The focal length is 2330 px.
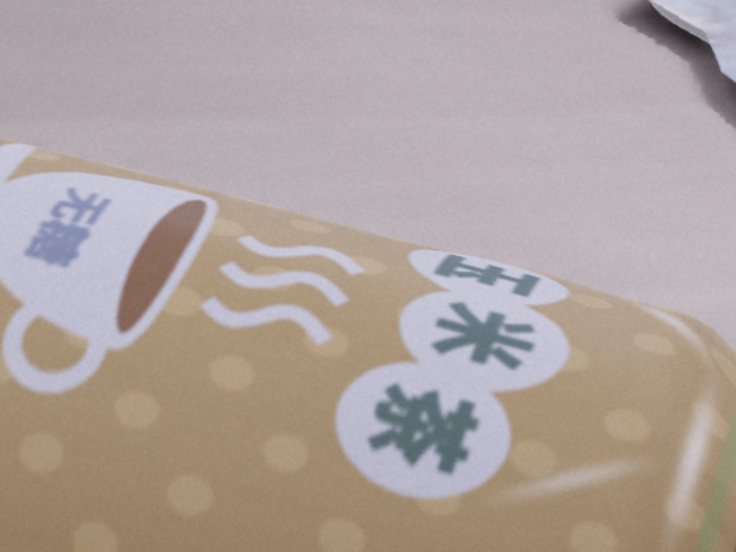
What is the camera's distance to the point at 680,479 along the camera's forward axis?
0.863 feet

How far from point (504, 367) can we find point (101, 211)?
0.054m

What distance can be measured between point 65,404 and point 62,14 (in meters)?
0.262

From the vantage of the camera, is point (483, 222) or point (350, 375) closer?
point (350, 375)

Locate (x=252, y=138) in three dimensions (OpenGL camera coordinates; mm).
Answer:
(-23, 28, -472)

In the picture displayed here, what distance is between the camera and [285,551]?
0.859 feet

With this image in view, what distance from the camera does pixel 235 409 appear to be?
0.266 meters

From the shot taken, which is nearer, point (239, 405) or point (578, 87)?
point (239, 405)

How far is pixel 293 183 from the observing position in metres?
0.455

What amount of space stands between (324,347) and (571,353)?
0.029m

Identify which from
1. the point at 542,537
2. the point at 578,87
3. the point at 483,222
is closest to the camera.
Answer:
the point at 542,537

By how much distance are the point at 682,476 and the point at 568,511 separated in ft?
0.047

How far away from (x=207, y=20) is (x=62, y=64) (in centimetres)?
4.9

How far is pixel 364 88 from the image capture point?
50.8 centimetres

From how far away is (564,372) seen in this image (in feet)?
0.879

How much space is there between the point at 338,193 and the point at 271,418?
0.192 meters

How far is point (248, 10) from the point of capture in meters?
0.541

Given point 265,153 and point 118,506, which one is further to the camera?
point 265,153

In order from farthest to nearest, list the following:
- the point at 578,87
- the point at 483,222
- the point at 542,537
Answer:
1. the point at 578,87
2. the point at 483,222
3. the point at 542,537

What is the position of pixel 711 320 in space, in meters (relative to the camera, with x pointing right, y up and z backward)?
(0.063, -0.008, -0.429)

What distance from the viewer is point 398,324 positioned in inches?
10.70

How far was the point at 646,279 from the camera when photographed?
1.448 feet

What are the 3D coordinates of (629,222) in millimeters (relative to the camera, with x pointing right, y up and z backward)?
(52, 11, -464)
